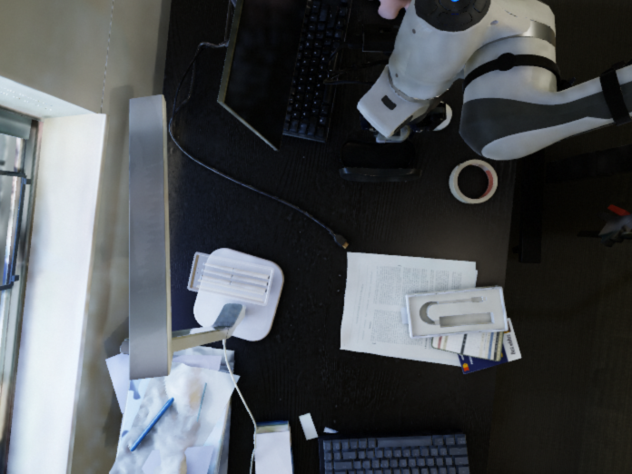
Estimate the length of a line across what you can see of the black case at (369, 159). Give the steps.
Actual span ~ 16.2 cm
Edges: (339, 159), (414, 159)
Apparent span = 414 - 339 = 75 px
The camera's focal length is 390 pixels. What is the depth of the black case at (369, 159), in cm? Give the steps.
Depth = focal length * actual span / apparent span = 390 * 16.2 / 75 = 84.2 cm
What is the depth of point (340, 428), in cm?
87.0
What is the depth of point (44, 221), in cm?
84.3
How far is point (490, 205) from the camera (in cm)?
86.0
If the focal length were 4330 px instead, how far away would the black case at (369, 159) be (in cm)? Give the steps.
Depth = focal length * actual span / apparent span = 4330 * 16.2 / 75 = 935.3 cm
